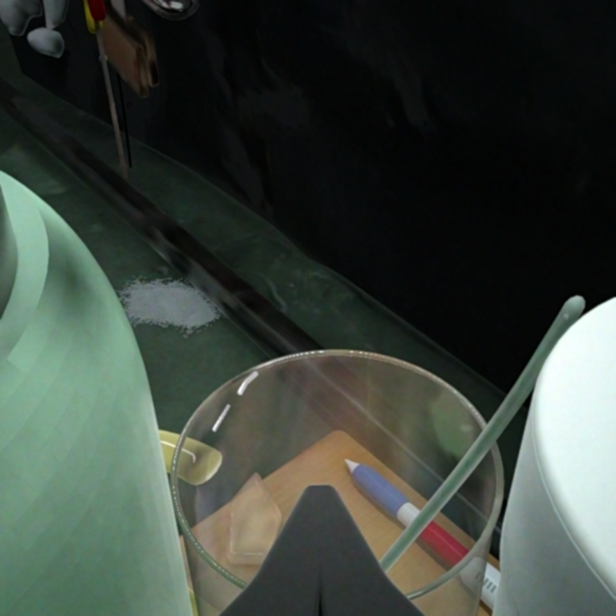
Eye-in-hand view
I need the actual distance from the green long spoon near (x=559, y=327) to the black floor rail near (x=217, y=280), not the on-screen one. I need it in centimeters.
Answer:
99.5 centimeters
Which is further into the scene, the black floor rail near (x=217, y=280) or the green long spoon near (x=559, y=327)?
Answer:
the black floor rail
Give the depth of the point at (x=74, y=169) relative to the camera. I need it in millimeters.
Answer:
1448 millimeters
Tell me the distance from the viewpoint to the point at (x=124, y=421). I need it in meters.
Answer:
0.071 meters
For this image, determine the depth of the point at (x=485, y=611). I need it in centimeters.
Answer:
24.9 centimeters
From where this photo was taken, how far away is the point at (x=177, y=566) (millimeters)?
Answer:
97 millimeters
